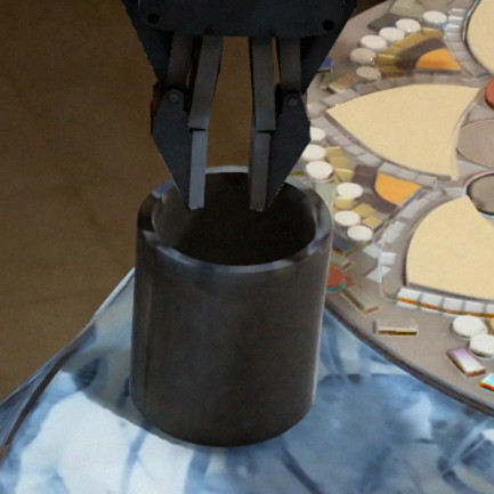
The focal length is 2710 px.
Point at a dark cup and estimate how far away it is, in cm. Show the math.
Position in the image: (250, 383)
Edge pixels: (223, 446), (237, 165)
Span in pixels = sqrt((237 - 223)^2 + (446 - 165)^2) = 281 px
Physical span ≈ 12.1 cm
Distance from the camera = focal length * physical span / span in pixels = 2710 * 12.1 / 281 = 116.7 cm
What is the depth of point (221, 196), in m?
1.173
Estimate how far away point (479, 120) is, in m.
1.401
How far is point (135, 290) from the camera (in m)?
1.145
